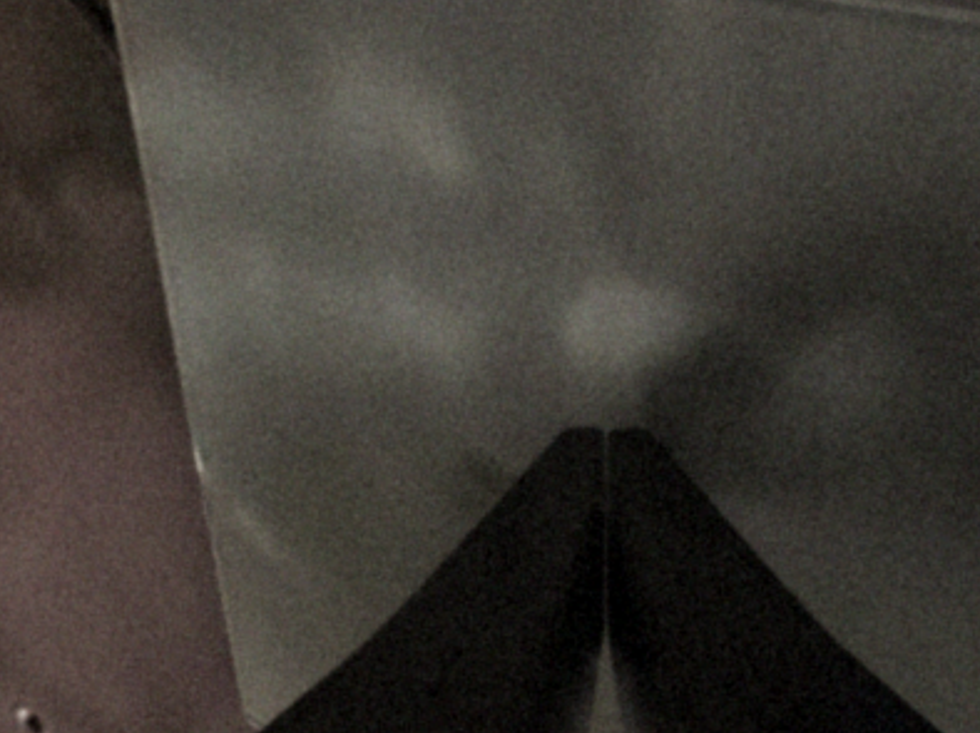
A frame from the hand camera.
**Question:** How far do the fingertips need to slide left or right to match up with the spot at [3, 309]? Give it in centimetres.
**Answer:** 9.4 cm left

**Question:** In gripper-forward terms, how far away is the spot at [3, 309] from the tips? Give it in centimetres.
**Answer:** Approx. 7.3 cm

